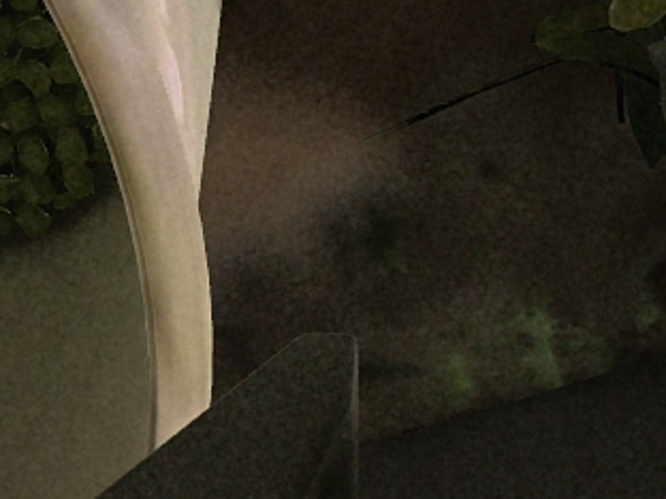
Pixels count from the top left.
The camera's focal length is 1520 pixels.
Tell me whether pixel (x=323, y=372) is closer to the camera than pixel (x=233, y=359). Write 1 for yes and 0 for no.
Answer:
1
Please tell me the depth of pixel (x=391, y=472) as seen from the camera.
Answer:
approximately 50 cm
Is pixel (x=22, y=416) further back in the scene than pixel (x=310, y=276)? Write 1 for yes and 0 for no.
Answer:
0
